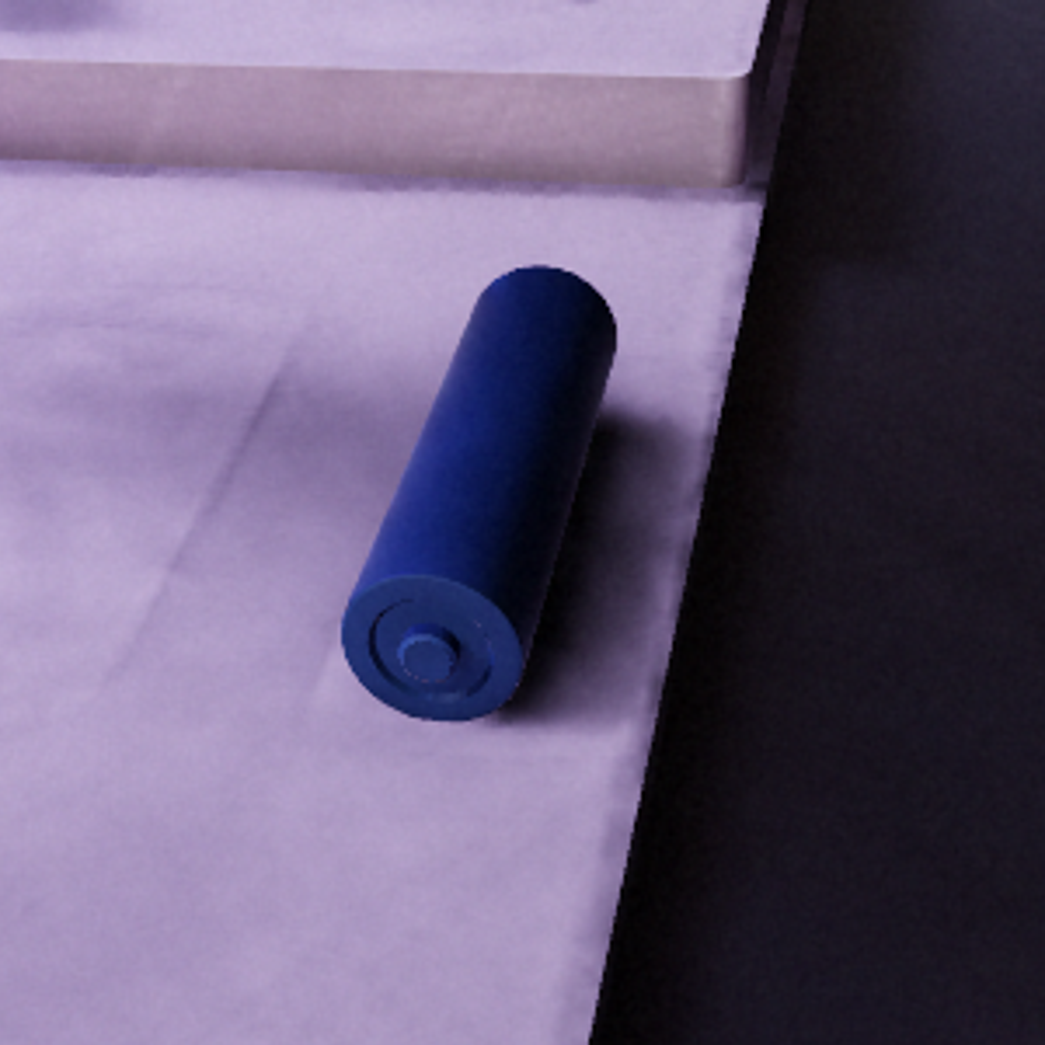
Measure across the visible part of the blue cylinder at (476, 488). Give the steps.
True size ≈ 1.4 cm
Opposite edges: (408, 461), (567, 525)
Apparent size = √((567 − 408)² + (525 − 461)²) = 171 px
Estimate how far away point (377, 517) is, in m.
0.163
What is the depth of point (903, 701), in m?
0.148
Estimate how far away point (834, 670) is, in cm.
15.1
